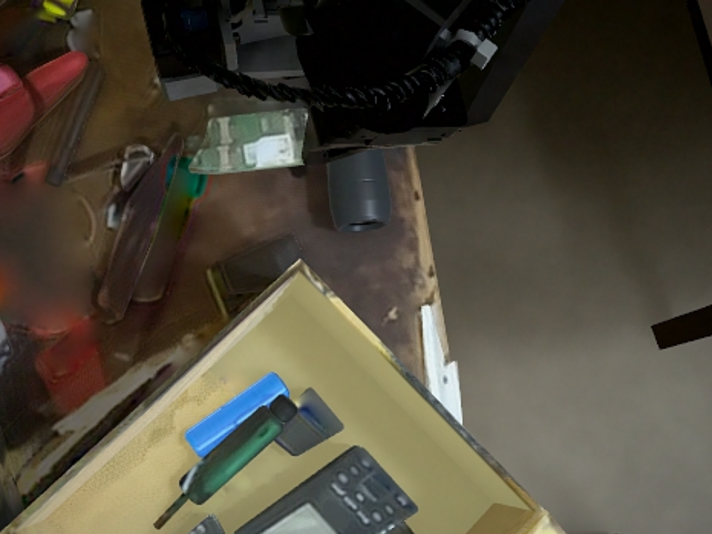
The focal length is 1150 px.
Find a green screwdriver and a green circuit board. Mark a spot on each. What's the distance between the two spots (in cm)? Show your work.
Green screwdriver: at (248, 444), depth ≈ 66.6 cm
Green circuit board: at (276, 146), depth ≈ 71.3 cm
Offset across the image ≈ 18.1 cm
Depth offset = 71.3 − 66.6 = 4.7 cm
Straight-line distance = √(offset across the image² + depth offset²) = √(18.1² + 4.7²) = 18.7 cm
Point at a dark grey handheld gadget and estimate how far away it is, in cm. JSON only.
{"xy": [365, 504], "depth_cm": 66.5}
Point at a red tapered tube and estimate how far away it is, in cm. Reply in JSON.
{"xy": [40, 91], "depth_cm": 69.3}
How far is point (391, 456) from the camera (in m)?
0.708
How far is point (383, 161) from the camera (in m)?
0.705
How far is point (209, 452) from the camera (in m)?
0.680
